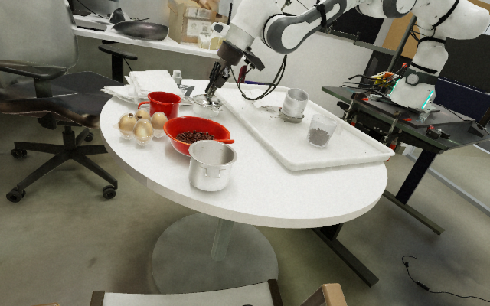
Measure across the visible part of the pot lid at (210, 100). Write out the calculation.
True span ~ 8.9 cm
Opposite edges: (195, 95), (220, 104)
Span in pixels = sqrt((220 - 195)**2 + (104 - 95)**2) = 27 px
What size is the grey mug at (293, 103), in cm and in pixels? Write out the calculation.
True span ~ 10.8 cm
Opposite edges: (290, 116), (299, 88)
Span in pixels = sqrt((299 - 290)**2 + (116 - 88)**2) = 29 px
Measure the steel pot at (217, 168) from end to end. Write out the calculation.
True span ~ 11.5 cm
Opposite edges: (212, 140), (212, 191)
Span in pixels = 191 - 140 = 51 px
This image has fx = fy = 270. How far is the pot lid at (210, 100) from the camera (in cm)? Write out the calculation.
Depth = focal length * true span / span in pixels = 270 * 8.9 / 27 = 89.0 cm
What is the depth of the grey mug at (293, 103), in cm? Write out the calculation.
Depth = focal length * true span / span in pixels = 270 * 10.8 / 29 = 100.6 cm
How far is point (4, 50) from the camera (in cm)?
120.5
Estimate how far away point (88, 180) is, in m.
1.55
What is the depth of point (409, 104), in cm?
111.2
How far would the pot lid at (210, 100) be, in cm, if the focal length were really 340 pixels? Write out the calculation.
Depth = focal length * true span / span in pixels = 340 * 8.9 / 27 = 112.1 cm
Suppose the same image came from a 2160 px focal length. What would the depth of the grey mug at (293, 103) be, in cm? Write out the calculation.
Depth = focal length * true span / span in pixels = 2160 * 10.8 / 29 = 804.4 cm
